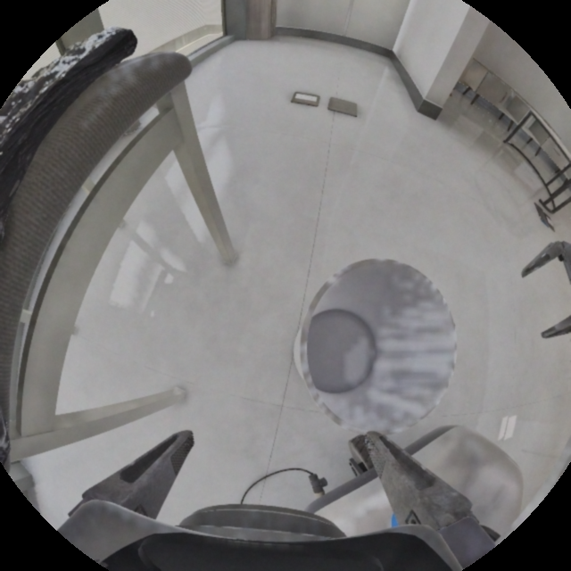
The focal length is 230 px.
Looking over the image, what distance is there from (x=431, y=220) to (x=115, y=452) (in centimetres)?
112.4

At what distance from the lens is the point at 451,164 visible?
28.91 inches

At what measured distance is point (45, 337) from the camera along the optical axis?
0.099m

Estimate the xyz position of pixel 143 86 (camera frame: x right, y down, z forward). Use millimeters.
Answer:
(-95, -133, 92)

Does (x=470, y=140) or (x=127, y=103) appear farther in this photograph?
(x=470, y=140)

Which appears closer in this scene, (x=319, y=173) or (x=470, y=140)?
(x=319, y=173)

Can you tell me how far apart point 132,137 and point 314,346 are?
1.025 m

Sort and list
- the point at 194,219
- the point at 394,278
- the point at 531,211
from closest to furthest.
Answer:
the point at 394,278, the point at 194,219, the point at 531,211

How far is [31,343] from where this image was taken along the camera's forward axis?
85 mm

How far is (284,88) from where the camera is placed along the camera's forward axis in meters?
0.802

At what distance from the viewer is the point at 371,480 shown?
0.235 metres

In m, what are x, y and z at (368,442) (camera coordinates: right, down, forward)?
(0.043, 0.080, 0.094)

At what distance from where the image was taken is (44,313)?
9.7cm

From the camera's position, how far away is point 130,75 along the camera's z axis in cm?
8.2

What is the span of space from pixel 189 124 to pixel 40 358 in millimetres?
254

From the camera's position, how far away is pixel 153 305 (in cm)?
48.5

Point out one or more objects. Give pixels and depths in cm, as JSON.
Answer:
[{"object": "dark chair", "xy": [128, 102], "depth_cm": 8.9}, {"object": "grey trash bin", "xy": [373, 336], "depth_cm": 49.2}]

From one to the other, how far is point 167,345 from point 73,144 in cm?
47.0
